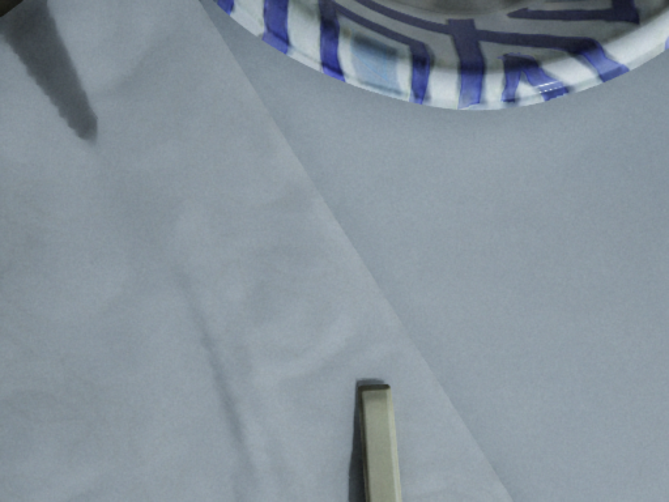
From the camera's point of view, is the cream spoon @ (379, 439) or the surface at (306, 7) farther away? cream spoon @ (379, 439)
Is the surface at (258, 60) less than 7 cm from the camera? no
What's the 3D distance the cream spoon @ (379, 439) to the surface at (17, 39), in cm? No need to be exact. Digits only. 16
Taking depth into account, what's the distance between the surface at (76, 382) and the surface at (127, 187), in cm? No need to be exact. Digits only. 7
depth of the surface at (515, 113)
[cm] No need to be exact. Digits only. 15
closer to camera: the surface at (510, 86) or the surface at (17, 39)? surface at (510, 86)
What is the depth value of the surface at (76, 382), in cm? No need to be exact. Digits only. 18
